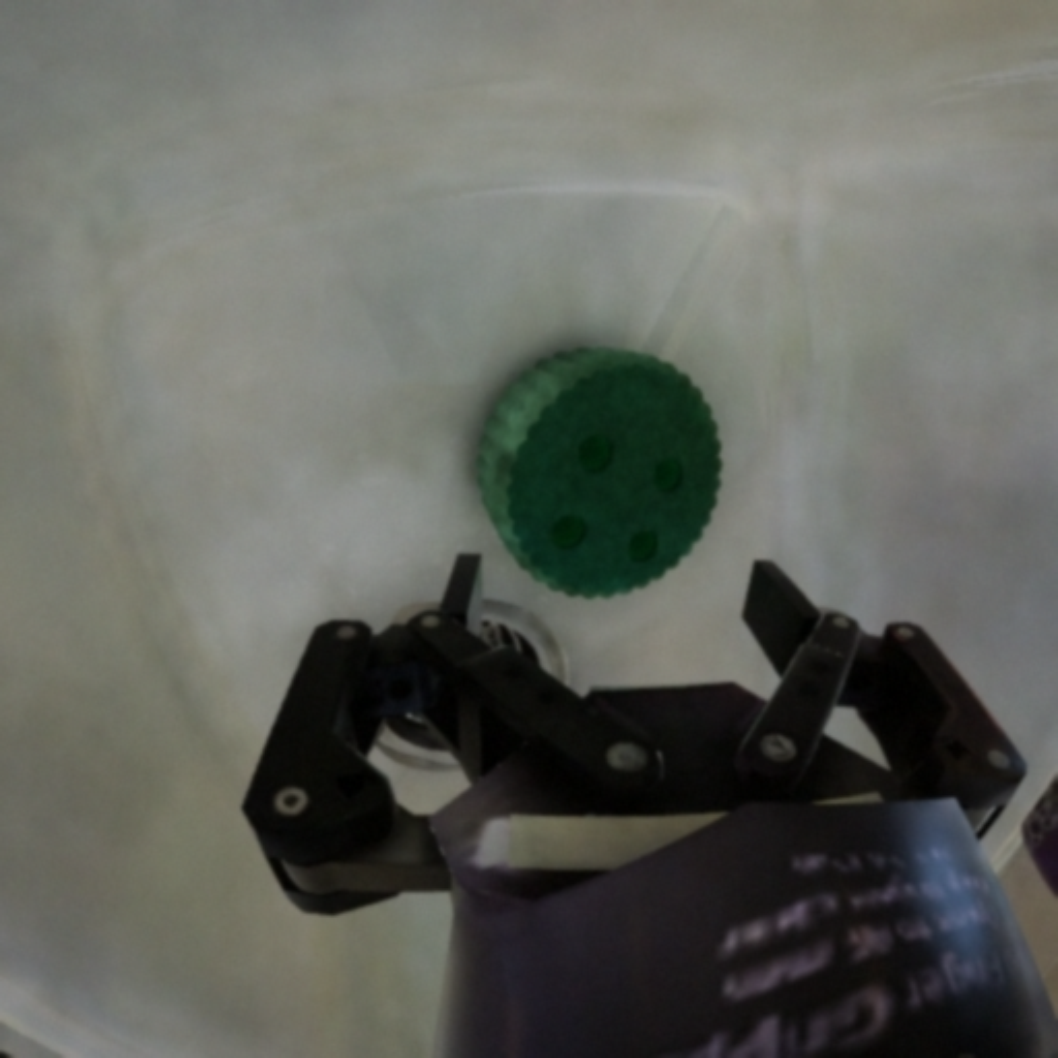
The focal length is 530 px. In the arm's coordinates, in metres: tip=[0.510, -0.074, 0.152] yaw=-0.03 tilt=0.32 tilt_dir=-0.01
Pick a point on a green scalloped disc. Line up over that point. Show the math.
Green scalloped disc: at (583, 505)
Going straight down, the gripper lands at: (549, 505)
Gap right in the image: about 0.000 m
Gap up in the image: about 0.013 m
Image right, in the arm's axes = (cos(yaw), sin(yaw)) = (cos(-0.03), sin(-0.03)) = (1.000, -0.030)
Image up, in the arm's axes = (-sin(yaw), cos(yaw)) = (0.030, 1.000)
Move = gap right * image right + gap up * image up = 0.000 * (1.000, -0.030) + 0.013 * (0.030, 1.000) = (0.000, 0.013) m
Target = tip + move = (0.510, -0.074) + (0.000, 0.013) = (0.510, -0.061) m
Distance to move = sqrt(0.000^2 + 0.013^2) = 0.013 m
Lined up to begin with (within 0.02 m)? 0.013 < 0.02, so yes
